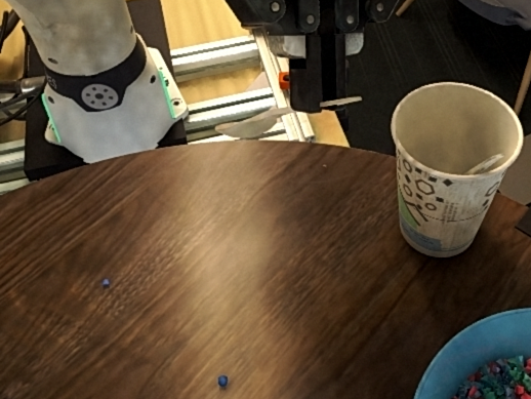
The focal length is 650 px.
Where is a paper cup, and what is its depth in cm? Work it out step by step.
Pixel: (443, 133)
Edges: (402, 233), (480, 88)
Span in pixels = √((480 − 402)² + (233 − 88)²) = 165 px
Actual span ≈ 12.7 cm
Distance = focal length × actual span / span in pixels = 650 × 12.7 / 165 = 50.0 cm
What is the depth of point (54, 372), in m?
0.438
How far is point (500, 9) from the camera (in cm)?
190.3
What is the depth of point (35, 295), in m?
0.477
